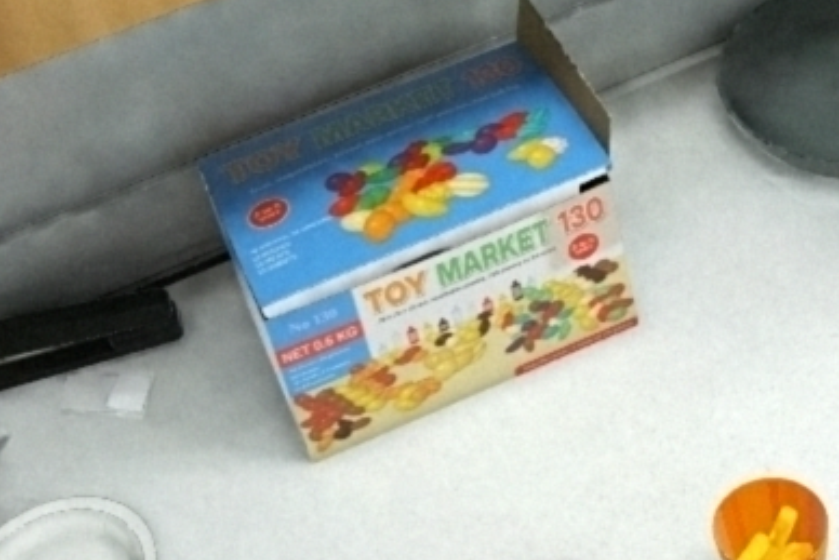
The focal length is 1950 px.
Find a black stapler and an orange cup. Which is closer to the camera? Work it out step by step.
Black stapler: at (81, 327), depth ≈ 159.9 cm
Orange cup: at (731, 530), depth ≈ 133.2 cm
Comparison: 133.2 < 159.9
Answer: orange cup
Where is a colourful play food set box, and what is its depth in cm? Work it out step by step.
Pixel: (416, 206)
Edge pixels: (246, 300), (609, 144)
Size in pixels = √((609 − 246)² + (300 − 144)²) = 395 px
Real size ≈ 29.2 cm
Distance from the camera = focal length × real size / size in pixels = 1950 × 29.2 / 395 = 144.2 cm
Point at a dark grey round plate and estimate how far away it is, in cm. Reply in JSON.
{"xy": [773, 68], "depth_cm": 177.8}
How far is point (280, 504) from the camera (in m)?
1.475
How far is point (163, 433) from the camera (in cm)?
155.0
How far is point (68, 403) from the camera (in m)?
1.590
